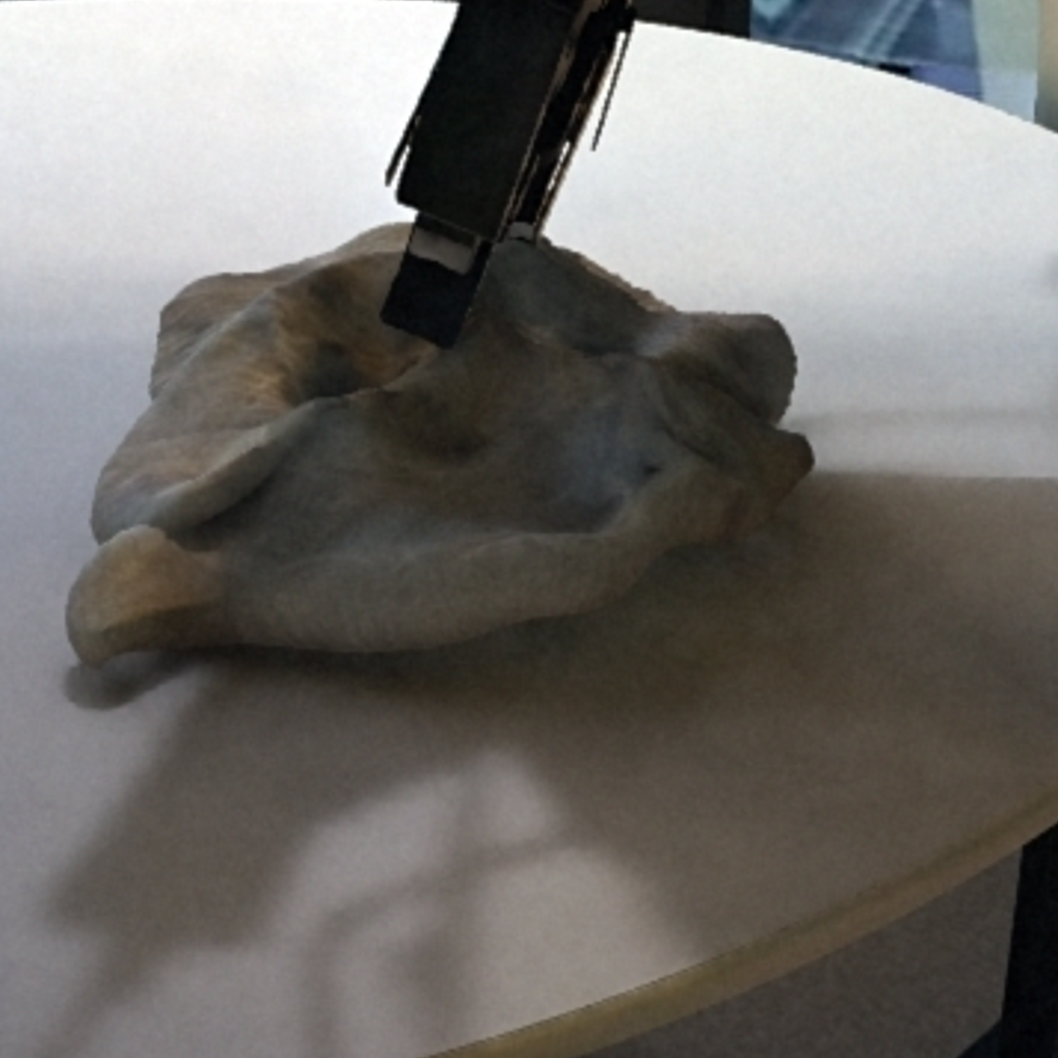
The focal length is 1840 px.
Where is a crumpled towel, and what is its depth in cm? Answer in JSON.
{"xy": [561, 407], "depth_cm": 47.9}
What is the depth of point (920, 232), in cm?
74.0
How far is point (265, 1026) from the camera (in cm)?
34.1
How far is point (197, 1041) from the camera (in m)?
0.337
